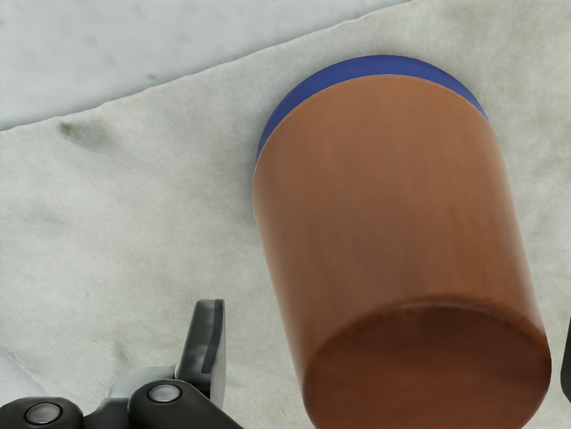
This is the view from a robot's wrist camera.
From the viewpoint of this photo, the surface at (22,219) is twenty-four centimetres away.
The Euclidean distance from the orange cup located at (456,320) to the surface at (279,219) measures six centimetres.
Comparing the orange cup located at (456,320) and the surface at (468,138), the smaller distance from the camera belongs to the orange cup located at (456,320).
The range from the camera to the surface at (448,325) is fourteen centimetres.
